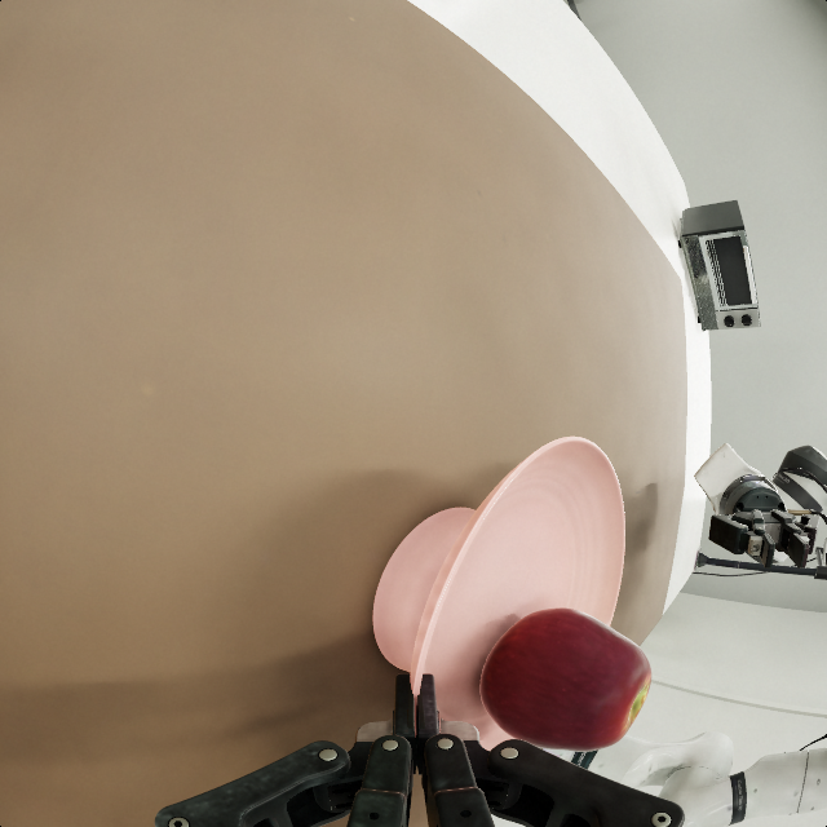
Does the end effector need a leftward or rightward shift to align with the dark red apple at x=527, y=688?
Right.
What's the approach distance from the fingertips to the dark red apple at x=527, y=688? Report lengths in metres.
0.015m.
